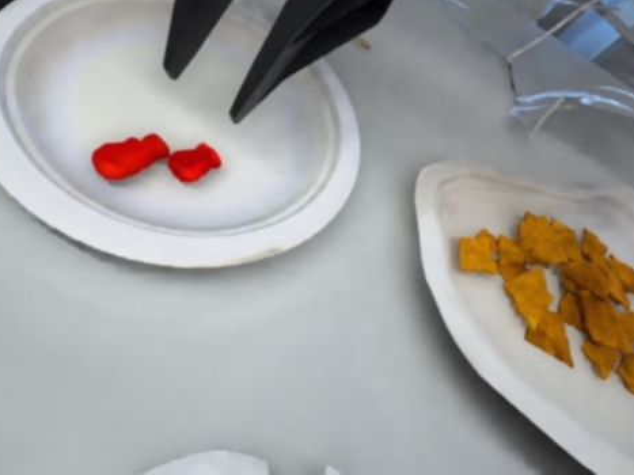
**Question:** What would a ruler say the jelly sweet located at 140,159 is, lengthwise? Give it in cm. Round it.
**Answer:** Best guess, 3 centimeters.

**Question:** Seen from the camera, which is farther off, the corn chip located at 627,368 or the crumpled clear plastic bag?
**Answer:** That would be the crumpled clear plastic bag.

**Question:** Could you tell me how far apart the crumpled clear plastic bag located at 627,40 and the jelly sweet located at 140,159 really are? Give it in cm. Round it.
**Answer:** Roughly 35 centimeters.

